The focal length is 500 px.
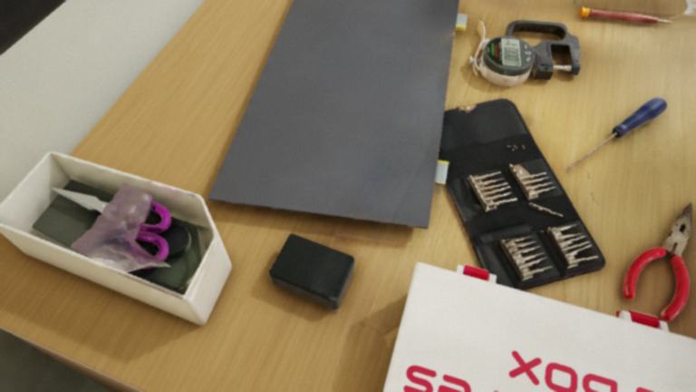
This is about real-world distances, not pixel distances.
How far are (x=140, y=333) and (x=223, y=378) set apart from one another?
3.17 inches

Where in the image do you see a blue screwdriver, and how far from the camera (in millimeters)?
[629, 122], 510 millimeters

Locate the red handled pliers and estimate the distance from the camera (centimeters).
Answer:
(680,238), 44.2 centimeters

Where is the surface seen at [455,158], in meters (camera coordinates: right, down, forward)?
(0.107, -0.037, 0.500)

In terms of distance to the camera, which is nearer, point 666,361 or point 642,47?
point 666,361

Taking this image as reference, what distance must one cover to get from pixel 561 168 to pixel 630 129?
0.087 metres

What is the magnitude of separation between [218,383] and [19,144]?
289 mm

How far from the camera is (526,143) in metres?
0.510

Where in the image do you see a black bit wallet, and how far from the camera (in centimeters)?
(484, 130), 51.5 centimeters

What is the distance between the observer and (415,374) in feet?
1.090

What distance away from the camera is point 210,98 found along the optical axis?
551 millimetres

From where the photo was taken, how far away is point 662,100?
20.51 inches

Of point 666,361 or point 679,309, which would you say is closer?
point 666,361

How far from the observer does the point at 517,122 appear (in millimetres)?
521

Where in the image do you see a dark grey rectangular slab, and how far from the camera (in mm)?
[339,94], 527 mm

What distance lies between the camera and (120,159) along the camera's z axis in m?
0.505

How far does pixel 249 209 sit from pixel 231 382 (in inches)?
6.16

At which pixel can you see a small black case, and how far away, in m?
(304, 269), 0.414 m

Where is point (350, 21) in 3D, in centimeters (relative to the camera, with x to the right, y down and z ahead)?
(0.3, -20.6, 59.4)

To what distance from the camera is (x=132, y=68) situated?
574 millimetres

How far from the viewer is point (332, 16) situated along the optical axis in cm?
59.9

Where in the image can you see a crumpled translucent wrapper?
(106, 234)
